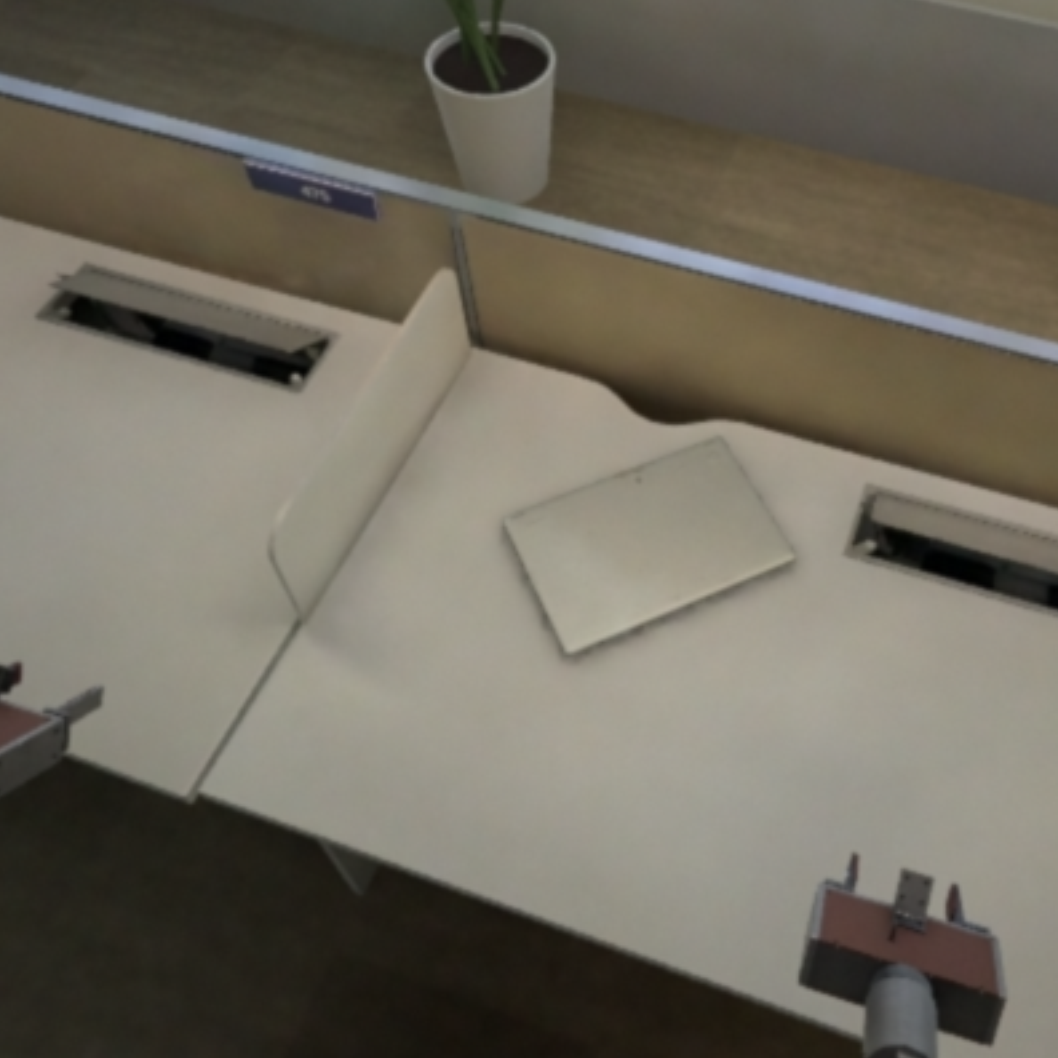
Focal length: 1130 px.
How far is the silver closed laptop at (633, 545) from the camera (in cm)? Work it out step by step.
Actual size ≈ 36.2 cm
Opposite edges: (534, 588), (758, 493)
Apparent size = √((758 − 534)² + (588 − 493)²) = 243 px
Depth = focal length × actual size / apparent size = 1130 × 36.2 / 243 = 168.3 cm
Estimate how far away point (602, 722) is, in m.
1.492
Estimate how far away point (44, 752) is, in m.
1.024
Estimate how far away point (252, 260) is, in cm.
194.2
